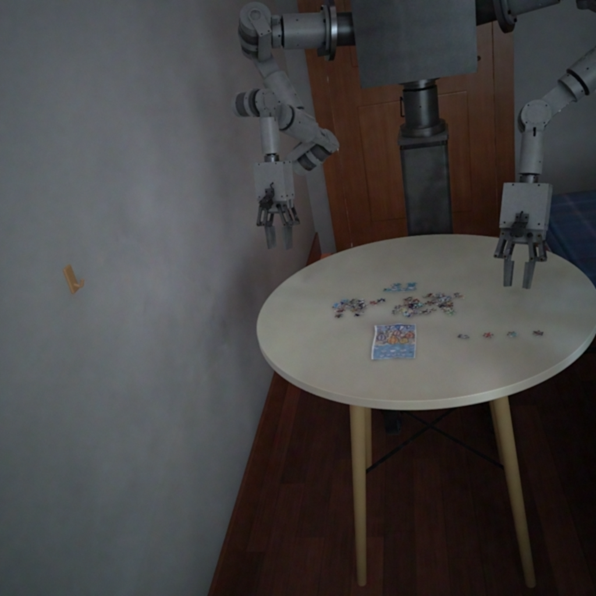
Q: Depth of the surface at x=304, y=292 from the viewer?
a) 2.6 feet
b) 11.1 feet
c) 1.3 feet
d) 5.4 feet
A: d
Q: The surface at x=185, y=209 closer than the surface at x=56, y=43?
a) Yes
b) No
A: b
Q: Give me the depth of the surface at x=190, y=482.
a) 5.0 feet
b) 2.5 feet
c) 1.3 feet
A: a
